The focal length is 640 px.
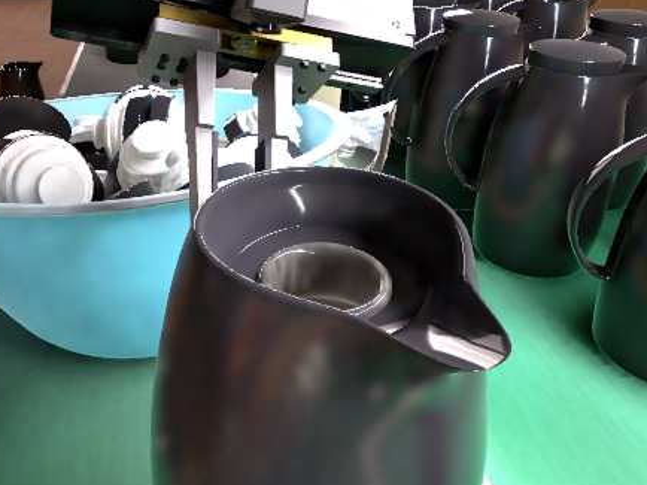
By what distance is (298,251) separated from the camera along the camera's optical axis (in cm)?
21.0

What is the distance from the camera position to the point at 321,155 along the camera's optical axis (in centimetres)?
44.1

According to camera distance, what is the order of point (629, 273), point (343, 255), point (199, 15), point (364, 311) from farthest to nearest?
point (629, 273) > point (199, 15) > point (343, 255) > point (364, 311)

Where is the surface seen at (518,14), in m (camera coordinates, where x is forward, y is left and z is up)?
(0.855, -0.255, 0.301)

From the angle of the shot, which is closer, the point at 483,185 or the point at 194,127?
the point at 194,127

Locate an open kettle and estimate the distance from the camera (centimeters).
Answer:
(301, 378), 15.8 centimeters

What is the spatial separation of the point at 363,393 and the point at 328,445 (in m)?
0.017

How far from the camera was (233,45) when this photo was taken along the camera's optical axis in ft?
0.855

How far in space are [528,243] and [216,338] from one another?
1.636ft

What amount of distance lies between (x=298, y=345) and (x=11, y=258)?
0.313 metres

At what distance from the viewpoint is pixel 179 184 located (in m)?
0.414

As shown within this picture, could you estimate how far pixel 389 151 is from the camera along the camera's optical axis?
860 mm

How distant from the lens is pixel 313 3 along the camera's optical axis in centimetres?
26.6

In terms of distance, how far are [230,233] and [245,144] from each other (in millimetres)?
296

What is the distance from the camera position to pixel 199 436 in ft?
0.577

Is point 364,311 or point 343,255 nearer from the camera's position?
point 364,311

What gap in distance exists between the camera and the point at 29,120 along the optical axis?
56.9 centimetres

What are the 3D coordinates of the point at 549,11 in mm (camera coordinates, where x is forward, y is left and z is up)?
(830, -286, 294)
